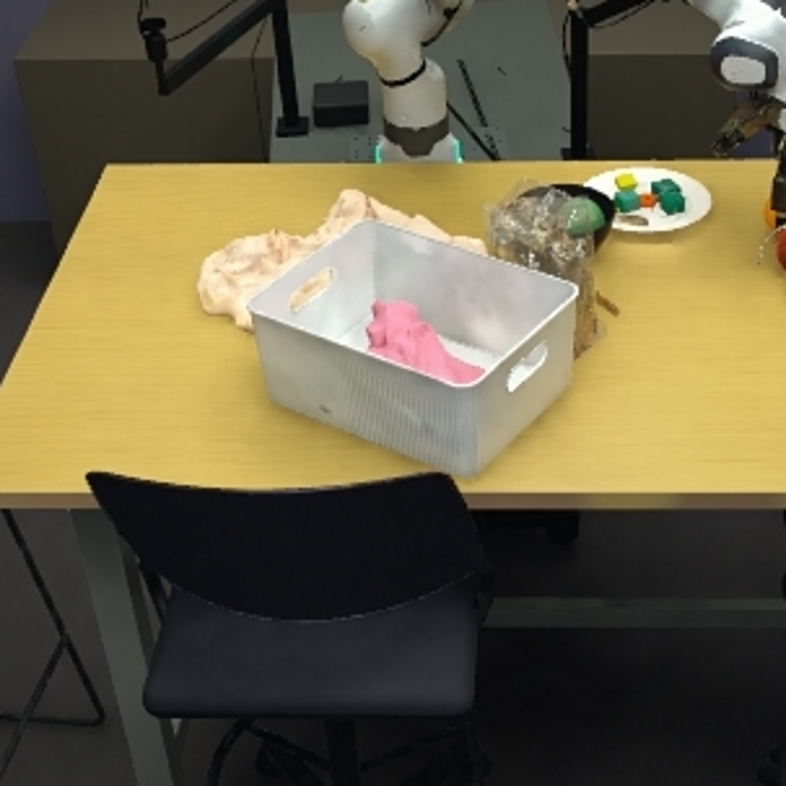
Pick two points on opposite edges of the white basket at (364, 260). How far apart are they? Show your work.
Physical size ≈ 44.7 cm
Opposite edges: (255, 293), (560, 394)
Apparent size = √((560 - 255)² + (394 - 293)²) = 321 px
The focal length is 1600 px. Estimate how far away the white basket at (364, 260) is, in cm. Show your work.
Depth = focal length × physical size / apparent size = 1600 × 44.7 / 321 = 222.8 cm
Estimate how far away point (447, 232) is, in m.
2.650
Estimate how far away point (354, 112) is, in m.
3.183
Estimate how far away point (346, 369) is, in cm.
213.2
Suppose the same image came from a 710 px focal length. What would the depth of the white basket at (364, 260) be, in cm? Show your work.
Depth = focal length × physical size / apparent size = 710 × 44.7 / 321 = 98.9 cm
